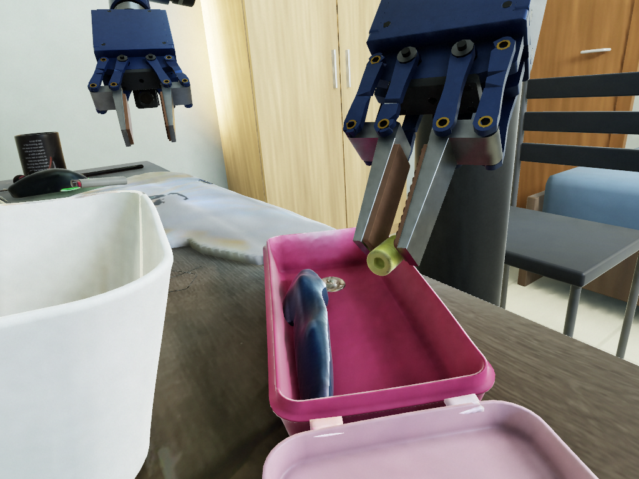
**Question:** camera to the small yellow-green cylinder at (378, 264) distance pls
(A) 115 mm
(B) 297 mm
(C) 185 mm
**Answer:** C

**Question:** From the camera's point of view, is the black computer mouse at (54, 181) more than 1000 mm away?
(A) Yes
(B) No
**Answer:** B

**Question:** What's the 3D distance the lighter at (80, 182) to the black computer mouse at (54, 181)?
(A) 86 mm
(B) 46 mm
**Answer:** A

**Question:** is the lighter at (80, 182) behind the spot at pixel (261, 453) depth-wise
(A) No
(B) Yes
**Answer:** B

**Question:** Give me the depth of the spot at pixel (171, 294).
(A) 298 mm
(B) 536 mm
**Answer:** A

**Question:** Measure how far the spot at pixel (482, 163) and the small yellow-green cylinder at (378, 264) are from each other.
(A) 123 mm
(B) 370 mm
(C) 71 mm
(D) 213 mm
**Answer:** C

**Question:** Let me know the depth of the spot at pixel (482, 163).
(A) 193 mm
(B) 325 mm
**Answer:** A

